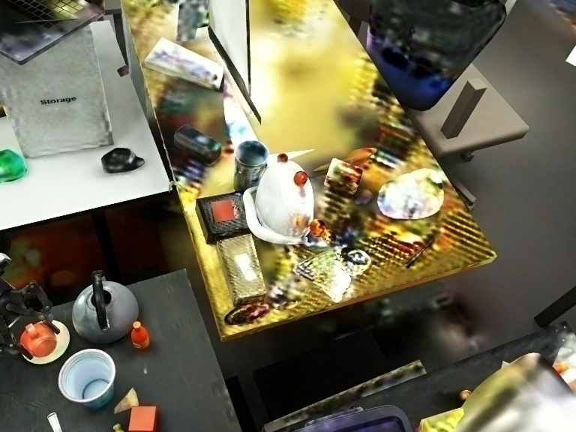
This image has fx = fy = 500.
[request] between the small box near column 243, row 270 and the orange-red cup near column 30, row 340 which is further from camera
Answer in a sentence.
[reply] Of the pair the small box near column 243, row 270 and the orange-red cup near column 30, row 340, the one farther out is the small box.
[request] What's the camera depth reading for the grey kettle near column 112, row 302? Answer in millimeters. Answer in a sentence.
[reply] Measured from the camera, the grey kettle near column 112, row 302 is 1049 millimetres away.
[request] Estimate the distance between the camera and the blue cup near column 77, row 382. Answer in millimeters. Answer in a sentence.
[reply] The image puts the blue cup near column 77, row 382 at a depth of 997 millimetres.
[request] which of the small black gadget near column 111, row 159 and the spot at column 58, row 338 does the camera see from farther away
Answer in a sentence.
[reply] Of the small black gadget near column 111, row 159 and the spot at column 58, row 338, the more distant from the viewpoint is the small black gadget near column 111, row 159.
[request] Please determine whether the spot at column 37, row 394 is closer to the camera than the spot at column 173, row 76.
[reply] yes
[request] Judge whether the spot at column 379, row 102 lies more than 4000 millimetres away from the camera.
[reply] no
